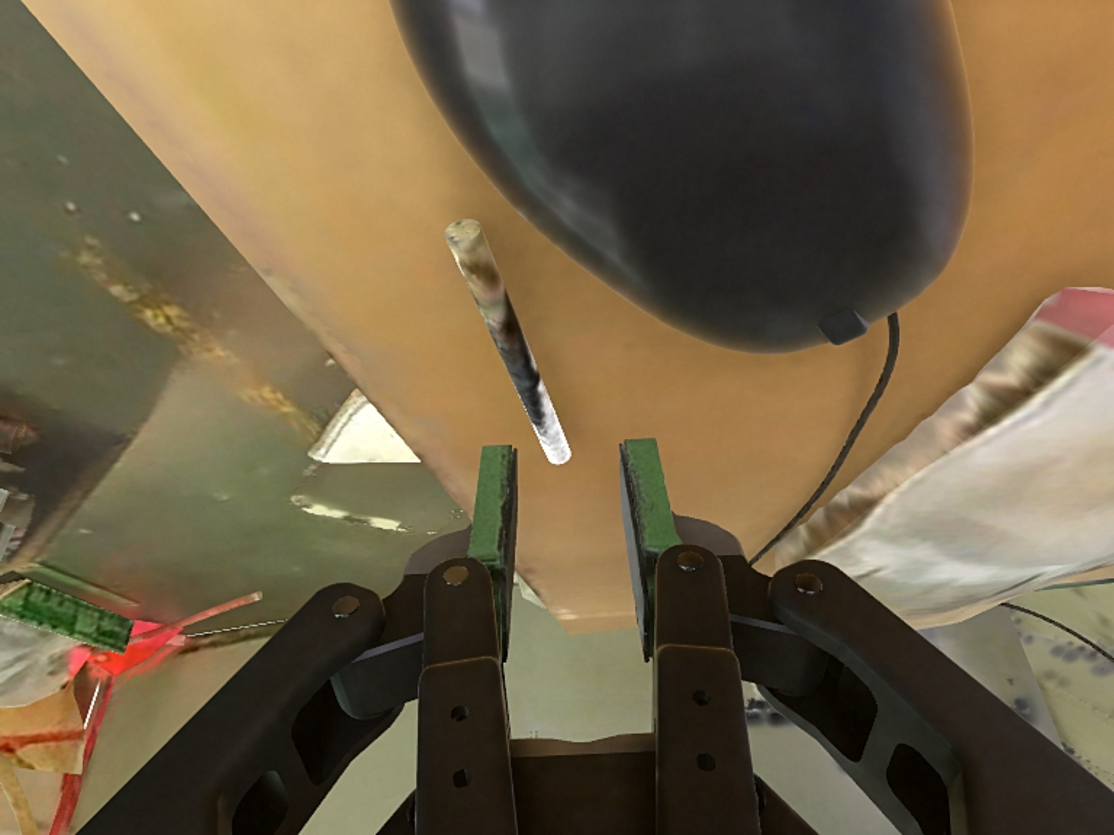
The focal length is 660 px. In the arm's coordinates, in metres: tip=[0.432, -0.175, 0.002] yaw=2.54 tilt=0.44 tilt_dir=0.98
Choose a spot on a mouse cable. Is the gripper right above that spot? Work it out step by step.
Mouse cable: pixel (884, 383)
Spot straight below the gripper: (564, 394)
Offset right in the picture ≈ 0.080 m
Offset up in the picture ≈ 0.007 m
Picture right, in the arm's axes = (cos(yaw), sin(yaw)) = (cos(2.54), sin(2.54)) = (-0.824, 0.566)
Picture up, in the arm's axes = (-sin(yaw), cos(yaw)) = (-0.566, -0.824)
Move = offset right * picture right + offset up * picture up = 0.080 * (-0.824, 0.566) + 0.007 * (-0.566, -0.824) = (-0.070, 0.040) m
Target = tip + move = (0.432, -0.175) + (-0.070, 0.040) = (0.362, -0.135) m
Length of the move = sqrt((-0.070)^2 + 0.040^2) = 0.081 m
Lined up (within 0.02 m)? 0.081 >= 0.02, so no
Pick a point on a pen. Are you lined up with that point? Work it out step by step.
Pen: pixel (534, 396)
Spot straight below the gripper: (564, 394)
Offset right in the picture ≈ -0.007 m
Offset up in the picture ≈ 0.010 m
Picture right, in the arm's axes = (cos(yaw), sin(yaw)) = (cos(2.54), sin(2.54)) = (-0.824, 0.566)
Picture up, in the arm's axes = (-sin(yaw), cos(yaw)) = (-0.566, -0.824)
Move = offset right * picture right + offset up * picture up = -0.007 * (-0.824, 0.566) + 0.010 * (-0.566, -0.824) = (0.000, -0.012) m
Target = tip + move = (0.432, -0.175) + (0.000, -0.012) = (0.432, -0.187) m
Length of the move = sqrt(0.000^2 + (-0.012)^2) = 0.012 m
Lined up (within 0.02 m)? 0.012 < 0.02, so yes
